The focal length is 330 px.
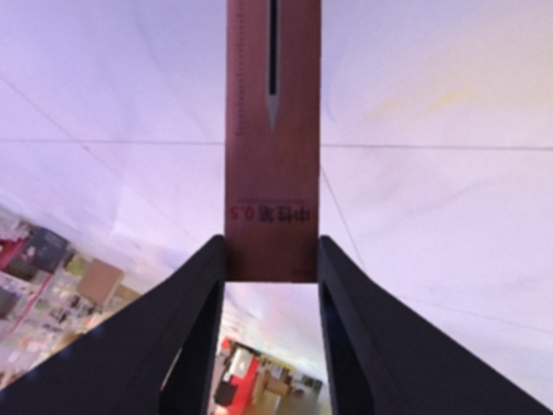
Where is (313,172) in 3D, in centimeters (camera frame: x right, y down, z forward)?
(1.3, -1.2, 11.7)

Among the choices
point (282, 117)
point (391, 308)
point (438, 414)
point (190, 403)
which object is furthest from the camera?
point (282, 117)

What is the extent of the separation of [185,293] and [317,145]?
69 mm

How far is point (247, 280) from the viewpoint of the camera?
11.7 centimetres

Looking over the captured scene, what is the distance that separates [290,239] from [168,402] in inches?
2.36

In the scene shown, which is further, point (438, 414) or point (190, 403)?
point (190, 403)

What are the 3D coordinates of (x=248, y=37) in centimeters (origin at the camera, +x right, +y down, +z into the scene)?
(-1.0, -5.9, 11.6)

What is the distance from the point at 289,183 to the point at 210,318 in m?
0.051

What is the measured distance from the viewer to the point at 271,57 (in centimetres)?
11.5

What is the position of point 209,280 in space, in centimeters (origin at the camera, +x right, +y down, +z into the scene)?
(-1.8, 2.0, 9.0)

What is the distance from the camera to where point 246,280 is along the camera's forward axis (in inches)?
4.61

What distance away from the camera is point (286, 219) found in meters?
0.117

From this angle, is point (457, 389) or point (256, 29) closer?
point (457, 389)

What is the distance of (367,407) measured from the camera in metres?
0.087

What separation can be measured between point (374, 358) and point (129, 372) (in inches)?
1.53

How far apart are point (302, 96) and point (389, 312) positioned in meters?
0.078

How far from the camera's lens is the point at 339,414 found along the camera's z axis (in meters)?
0.086

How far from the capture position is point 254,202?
117 mm

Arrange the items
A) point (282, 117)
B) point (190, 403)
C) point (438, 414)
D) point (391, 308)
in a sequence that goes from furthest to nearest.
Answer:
point (282, 117) → point (190, 403) → point (391, 308) → point (438, 414)

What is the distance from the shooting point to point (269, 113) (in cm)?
11.5

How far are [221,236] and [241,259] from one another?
13mm

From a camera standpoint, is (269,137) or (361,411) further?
(269,137)

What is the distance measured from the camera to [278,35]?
0.378 feet
